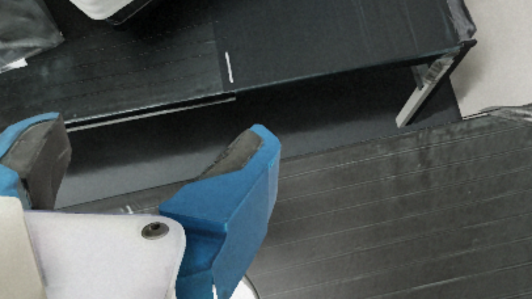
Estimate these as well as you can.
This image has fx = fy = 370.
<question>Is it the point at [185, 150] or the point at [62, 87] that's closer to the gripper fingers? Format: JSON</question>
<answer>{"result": "point at [62, 87]"}</answer>
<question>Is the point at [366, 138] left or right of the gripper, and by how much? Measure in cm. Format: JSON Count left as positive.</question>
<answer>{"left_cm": -15.6}</answer>
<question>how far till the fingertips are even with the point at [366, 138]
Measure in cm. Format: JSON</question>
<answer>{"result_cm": 23.1}</answer>
